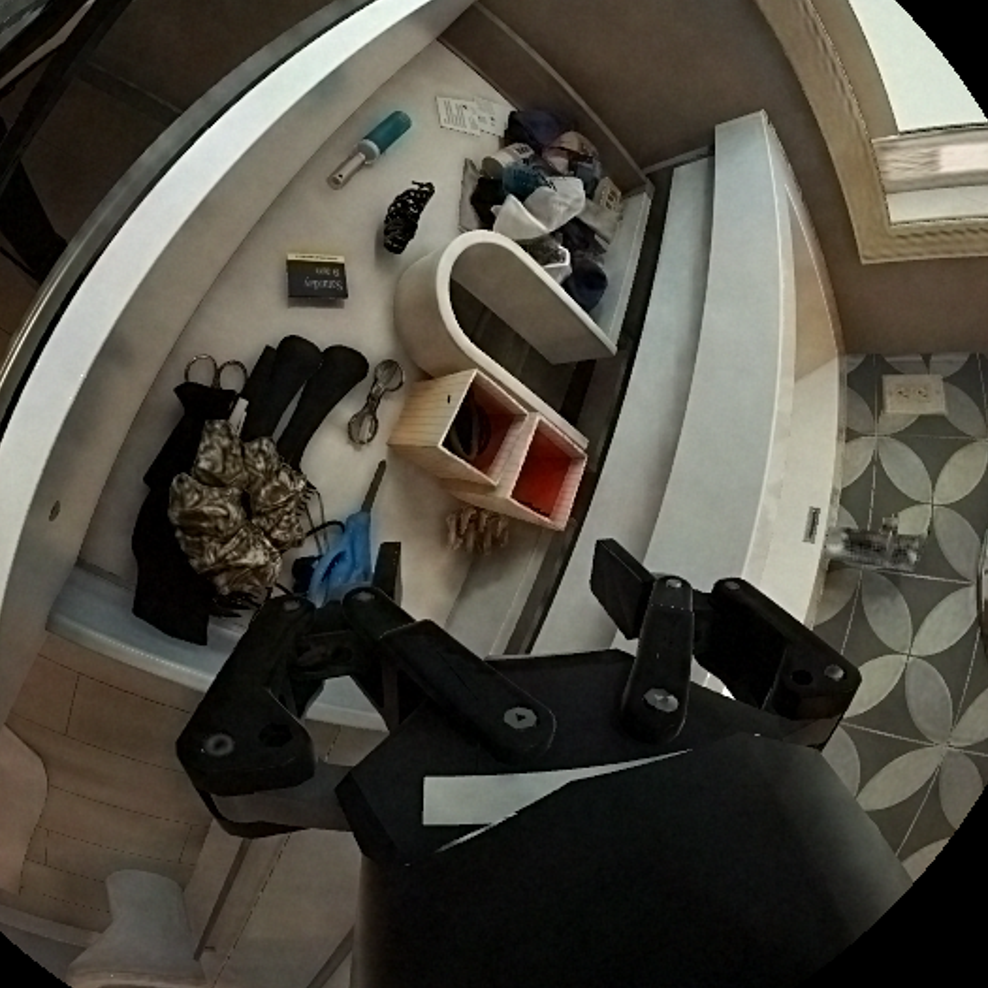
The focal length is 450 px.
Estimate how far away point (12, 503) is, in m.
0.094
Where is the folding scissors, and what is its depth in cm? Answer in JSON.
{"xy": [377, 384], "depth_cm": 35.9}
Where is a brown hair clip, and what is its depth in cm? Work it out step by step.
Location: (458, 525)
Endpoints: (448, 526), (508, 534)
Size in the image = sqrt((508 - 448)^2 + (534 - 526)^2) = 61 px
Physical size ≈ 5.4 cm
Distance from the camera = focal length * physical size / size in the image = 450 * 5.4 / 61 = 39.8 cm
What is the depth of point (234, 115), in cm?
12.2
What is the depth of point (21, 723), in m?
0.574
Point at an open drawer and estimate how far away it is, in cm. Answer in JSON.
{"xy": [89, 373], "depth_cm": 11.0}
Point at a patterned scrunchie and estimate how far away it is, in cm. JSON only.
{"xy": [202, 514], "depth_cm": 23.4}
